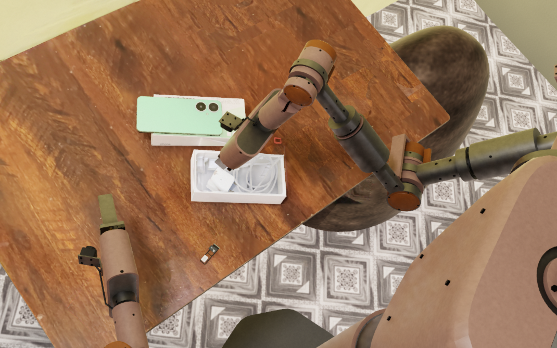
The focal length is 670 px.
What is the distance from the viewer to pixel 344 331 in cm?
127.6

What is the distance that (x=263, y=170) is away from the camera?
54.24 inches

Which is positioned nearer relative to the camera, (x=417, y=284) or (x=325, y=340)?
(x=417, y=284)

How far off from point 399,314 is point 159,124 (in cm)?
64.4

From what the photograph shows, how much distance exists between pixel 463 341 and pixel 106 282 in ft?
1.831

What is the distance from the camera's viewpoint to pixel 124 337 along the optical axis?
100.3cm

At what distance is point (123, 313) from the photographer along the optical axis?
102.4cm

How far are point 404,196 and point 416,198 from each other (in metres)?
0.022

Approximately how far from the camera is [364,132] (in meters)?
1.081

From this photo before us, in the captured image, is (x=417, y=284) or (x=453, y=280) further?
(x=417, y=284)

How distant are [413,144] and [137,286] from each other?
1.856ft

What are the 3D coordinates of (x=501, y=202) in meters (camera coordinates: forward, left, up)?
(0.776, -0.261, -0.034)

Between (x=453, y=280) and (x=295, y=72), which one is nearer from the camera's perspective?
(x=453, y=280)

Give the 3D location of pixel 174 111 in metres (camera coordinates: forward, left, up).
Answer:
(1.329, 0.207, 0.124)

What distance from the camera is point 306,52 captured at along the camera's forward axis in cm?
102.1

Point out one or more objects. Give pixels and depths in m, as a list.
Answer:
- mint green smartphone [186,120]: 1.327 m
- white charging cable [262,156]: 1.336 m

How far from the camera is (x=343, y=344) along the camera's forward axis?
1.213 metres

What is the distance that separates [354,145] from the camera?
42.85 inches
